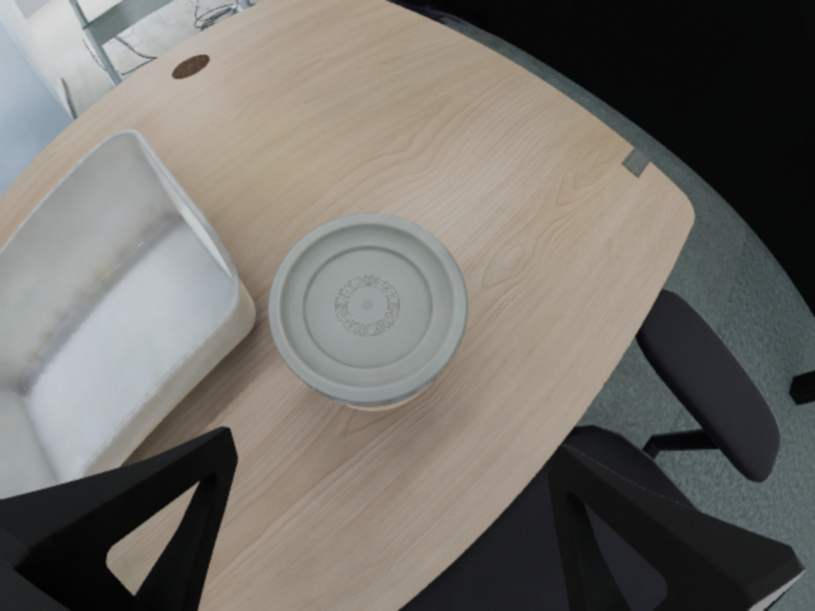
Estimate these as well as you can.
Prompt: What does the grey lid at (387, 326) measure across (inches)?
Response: 3.1 in

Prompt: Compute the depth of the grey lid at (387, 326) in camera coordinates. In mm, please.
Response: 147 mm

